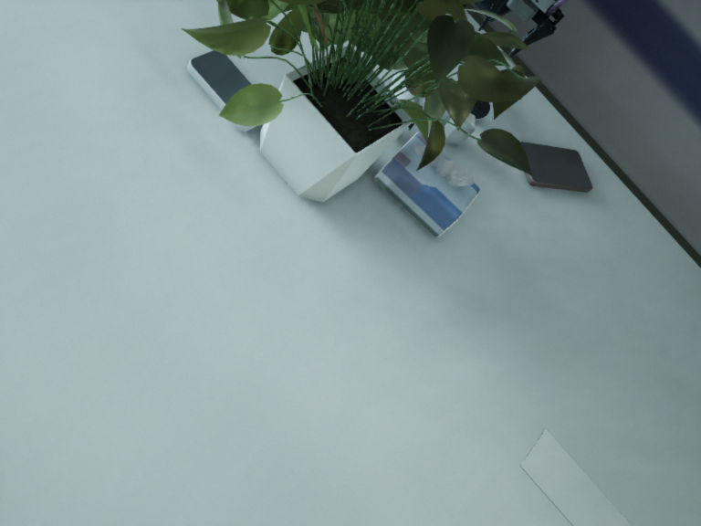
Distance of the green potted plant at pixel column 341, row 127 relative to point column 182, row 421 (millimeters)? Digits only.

392

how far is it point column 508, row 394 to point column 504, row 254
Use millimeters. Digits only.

228

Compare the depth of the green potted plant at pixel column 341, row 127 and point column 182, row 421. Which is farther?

green potted plant at pixel column 341, row 127

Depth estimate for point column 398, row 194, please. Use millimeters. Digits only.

1038

